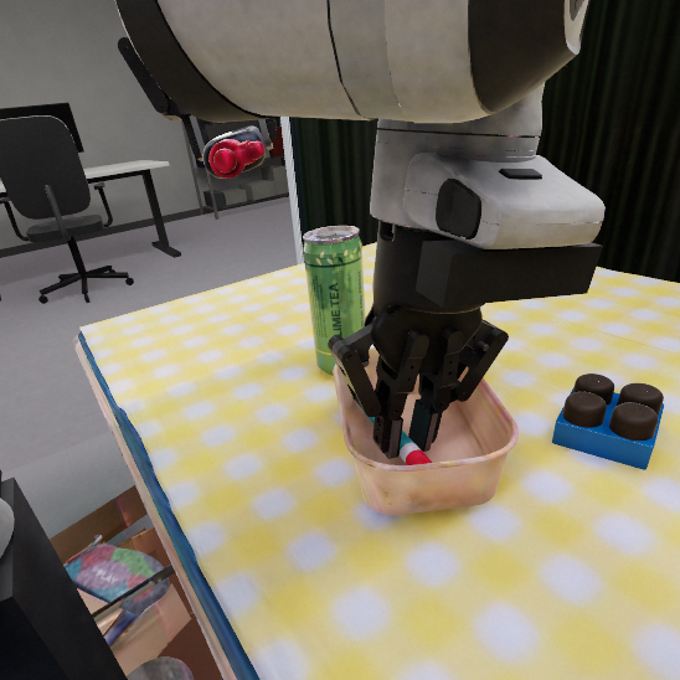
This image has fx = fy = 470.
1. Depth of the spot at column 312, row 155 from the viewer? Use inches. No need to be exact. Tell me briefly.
Looks like 45 inches.
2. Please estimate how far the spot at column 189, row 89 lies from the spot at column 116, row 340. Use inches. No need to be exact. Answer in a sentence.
My estimate is 20 inches.
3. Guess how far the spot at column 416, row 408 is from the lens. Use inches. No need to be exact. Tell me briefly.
Estimated at 14 inches.
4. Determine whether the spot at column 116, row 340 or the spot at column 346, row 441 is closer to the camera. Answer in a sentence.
The spot at column 346, row 441 is closer.
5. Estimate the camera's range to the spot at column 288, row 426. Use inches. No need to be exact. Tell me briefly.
17 inches from the camera.
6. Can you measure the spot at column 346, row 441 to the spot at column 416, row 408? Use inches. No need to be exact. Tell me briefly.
Straight line: 3 inches.
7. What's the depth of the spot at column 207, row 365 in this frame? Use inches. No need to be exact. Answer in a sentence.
I'd estimate 22 inches.
